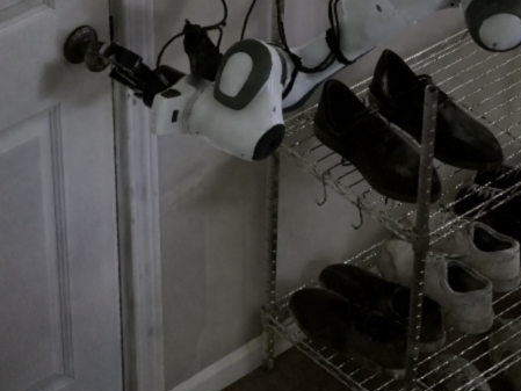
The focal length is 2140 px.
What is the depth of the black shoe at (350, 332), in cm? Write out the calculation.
Physical size ≈ 9.9 cm
Edges: (340, 352), (364, 306)
Size in the image = √((364 − 340)² + (352 − 306)²) = 52 px
Distance = focal length × physical size ÷ size in the image = 2140 × 9.9 ÷ 52 = 407.4 cm
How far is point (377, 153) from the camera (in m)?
3.710
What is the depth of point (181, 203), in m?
3.827
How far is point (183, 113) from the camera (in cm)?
330.4
